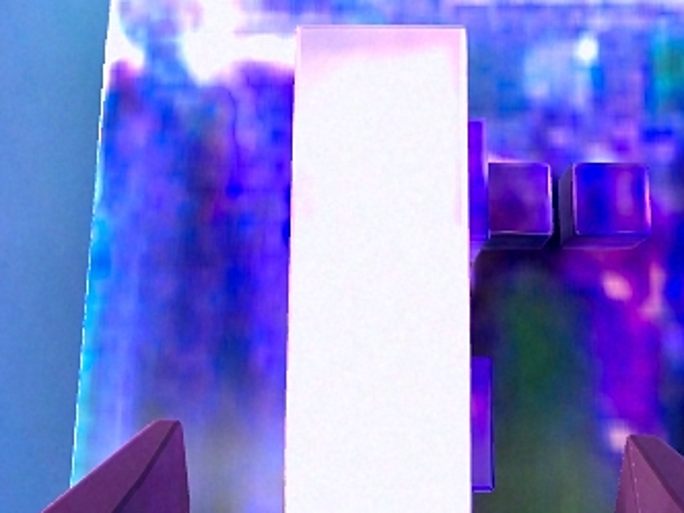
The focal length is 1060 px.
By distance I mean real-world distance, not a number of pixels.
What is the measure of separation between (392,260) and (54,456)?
8.4 cm

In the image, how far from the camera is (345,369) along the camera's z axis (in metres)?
0.111

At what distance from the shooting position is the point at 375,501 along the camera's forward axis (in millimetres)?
108

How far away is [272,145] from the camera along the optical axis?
0.149 meters

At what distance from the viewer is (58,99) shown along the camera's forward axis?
182 millimetres

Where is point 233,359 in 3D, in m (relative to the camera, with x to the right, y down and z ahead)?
(-0.015, 0.014, 0.144)

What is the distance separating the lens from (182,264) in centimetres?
14.6

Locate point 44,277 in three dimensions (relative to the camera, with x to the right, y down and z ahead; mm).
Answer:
(-50, 3, 176)

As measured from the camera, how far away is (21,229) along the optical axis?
7.00 inches

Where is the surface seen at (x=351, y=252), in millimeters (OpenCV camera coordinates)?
(1, 0, 113)

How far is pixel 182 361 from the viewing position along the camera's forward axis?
0.144 meters

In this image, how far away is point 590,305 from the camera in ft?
0.472

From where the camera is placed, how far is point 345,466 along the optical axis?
10.9cm
